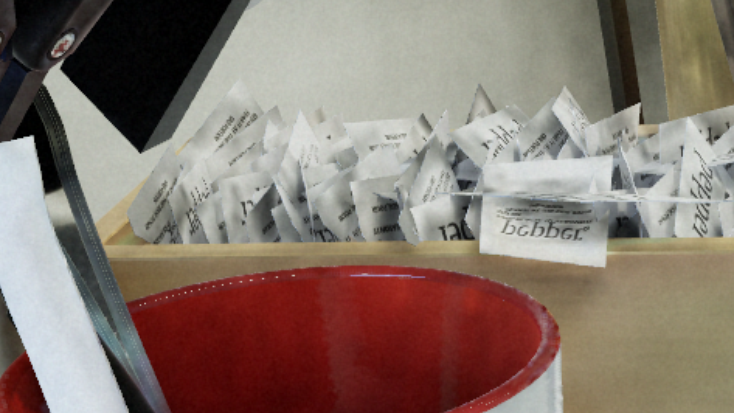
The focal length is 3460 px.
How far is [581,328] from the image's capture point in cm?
74.9

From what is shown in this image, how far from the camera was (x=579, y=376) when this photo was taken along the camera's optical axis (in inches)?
29.66

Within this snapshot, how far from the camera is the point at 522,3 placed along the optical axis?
0.992 meters

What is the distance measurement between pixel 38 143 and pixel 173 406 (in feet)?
0.163

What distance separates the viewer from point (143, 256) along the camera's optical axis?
777mm

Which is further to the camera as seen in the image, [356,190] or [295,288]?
[356,190]

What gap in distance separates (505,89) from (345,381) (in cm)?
41.4

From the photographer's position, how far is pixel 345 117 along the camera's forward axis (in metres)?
0.972

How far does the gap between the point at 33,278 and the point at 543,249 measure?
26.5 centimetres

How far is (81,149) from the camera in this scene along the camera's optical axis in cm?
93.7

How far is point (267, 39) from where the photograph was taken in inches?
37.64

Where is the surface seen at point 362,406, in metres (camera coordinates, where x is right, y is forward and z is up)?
(-0.001, 0.588, -0.034)

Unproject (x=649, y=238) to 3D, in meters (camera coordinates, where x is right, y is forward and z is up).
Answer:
(0.061, 0.746, -0.007)

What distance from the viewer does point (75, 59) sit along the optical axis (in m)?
0.580

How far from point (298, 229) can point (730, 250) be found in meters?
0.101

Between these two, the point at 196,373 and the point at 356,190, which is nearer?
the point at 196,373
